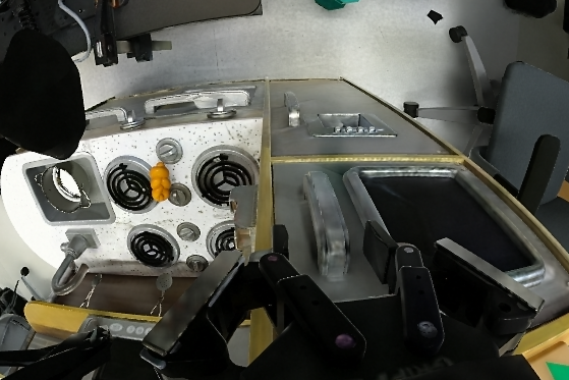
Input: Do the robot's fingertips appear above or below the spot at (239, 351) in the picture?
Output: Above
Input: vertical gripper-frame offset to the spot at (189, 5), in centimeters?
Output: 19.9 cm up
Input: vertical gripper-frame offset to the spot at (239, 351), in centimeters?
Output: 23.7 cm down
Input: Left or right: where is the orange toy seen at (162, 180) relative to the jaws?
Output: Left
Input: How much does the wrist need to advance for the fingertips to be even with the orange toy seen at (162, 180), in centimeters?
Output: 34.3 cm
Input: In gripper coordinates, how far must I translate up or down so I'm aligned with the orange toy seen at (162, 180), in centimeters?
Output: 5.6 cm down
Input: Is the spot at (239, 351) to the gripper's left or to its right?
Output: Left
